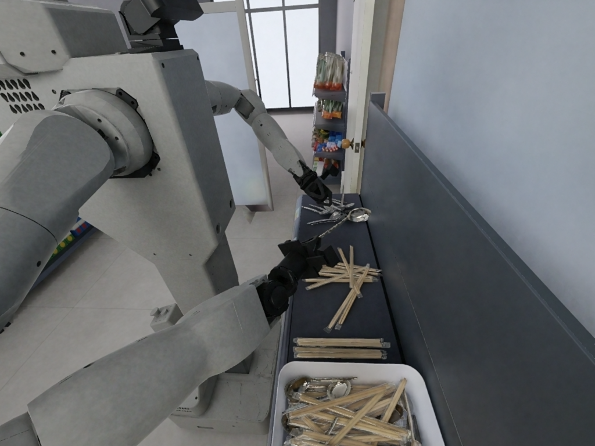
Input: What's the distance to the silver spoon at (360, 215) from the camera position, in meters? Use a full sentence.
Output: Relative to the camera, the silver spoon at (360, 215) sits at a depth of 0.650 m.
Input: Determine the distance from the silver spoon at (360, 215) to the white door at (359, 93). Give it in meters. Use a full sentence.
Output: Going straight from the silver spoon at (360, 215) to the white door at (359, 93) covers 0.907 m.
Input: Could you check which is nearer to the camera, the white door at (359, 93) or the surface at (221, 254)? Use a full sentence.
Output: When the white door at (359, 93) and the surface at (221, 254) are compared by distance to the camera, the closer is the surface at (221, 254).
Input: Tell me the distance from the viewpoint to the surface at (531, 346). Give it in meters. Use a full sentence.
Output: From the viewpoint of this photo, the surface at (531, 346) is 0.260 m away.
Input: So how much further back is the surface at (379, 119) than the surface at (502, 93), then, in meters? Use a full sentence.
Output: The depth gap between the surface at (502, 93) and the farther surface at (379, 119) is 0.472 m.
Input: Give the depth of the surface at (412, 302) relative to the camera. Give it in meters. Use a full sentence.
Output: The camera's distance to the surface at (412, 302) comes out to 0.593 m.
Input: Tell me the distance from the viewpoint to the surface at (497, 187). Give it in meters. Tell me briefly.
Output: The camera depth at the surface at (497, 187) is 0.434 m.
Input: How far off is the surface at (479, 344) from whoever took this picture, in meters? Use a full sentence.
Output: Relative to the camera, the surface at (479, 344) sits at a depth of 0.346 m.
